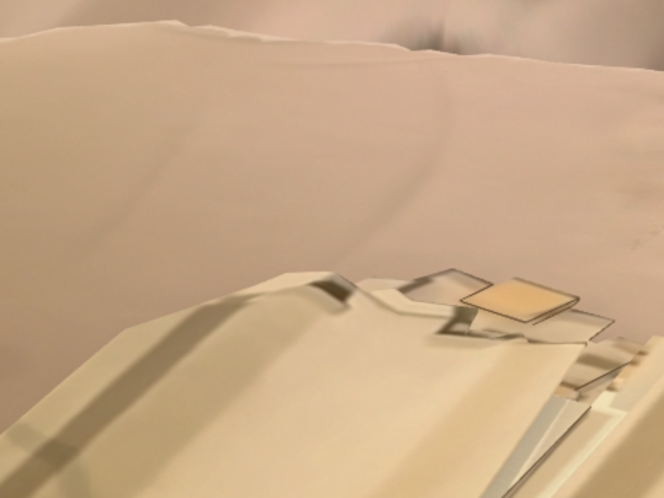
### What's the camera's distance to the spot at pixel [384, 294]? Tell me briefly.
Maybe 787 millimeters.

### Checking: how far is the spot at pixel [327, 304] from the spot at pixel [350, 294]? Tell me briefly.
Best guess: 9 millimeters.

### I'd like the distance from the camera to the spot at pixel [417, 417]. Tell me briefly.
722 millimeters from the camera.

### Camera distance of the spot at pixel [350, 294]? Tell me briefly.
About 781 millimeters.

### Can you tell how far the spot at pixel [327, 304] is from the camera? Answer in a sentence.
I'd say 774 millimeters.

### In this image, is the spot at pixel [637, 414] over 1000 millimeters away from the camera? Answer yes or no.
no

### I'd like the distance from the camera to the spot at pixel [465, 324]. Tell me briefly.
Roughly 775 millimeters.

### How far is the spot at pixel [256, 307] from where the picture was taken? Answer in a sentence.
The camera is 768 millimeters from the spot at pixel [256, 307].

